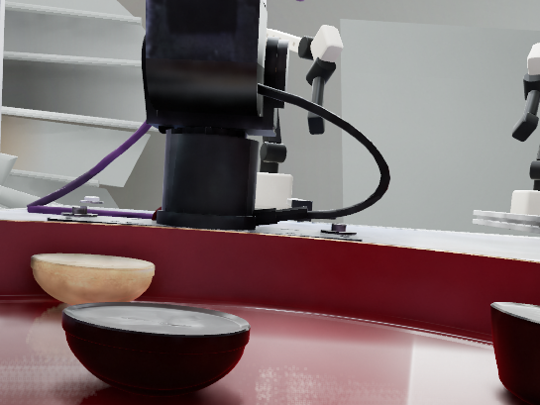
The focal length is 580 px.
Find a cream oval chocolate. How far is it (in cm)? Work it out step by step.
Pixel: (54, 277)
Opposite edges: (34, 279), (151, 279)
Size in the image = 151 − 34 = 117 px
True size ≈ 3.7 cm
Distance from the camera = focal length × true size ÷ size in the image = 580 × 3.7 ÷ 117 = 18.3 cm
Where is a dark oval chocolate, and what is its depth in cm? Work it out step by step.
Pixel: (163, 360)
Opposite edges: (67, 343), (241, 356)
Size in the image = √((241 − 67)² + (356 − 343)²) = 174 px
True size ≈ 3.3 cm
Distance from the camera = focal length × true size ÷ size in the image = 580 × 3.3 ÷ 174 = 11.0 cm
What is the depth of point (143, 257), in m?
0.207
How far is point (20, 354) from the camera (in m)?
0.132
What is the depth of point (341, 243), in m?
0.202
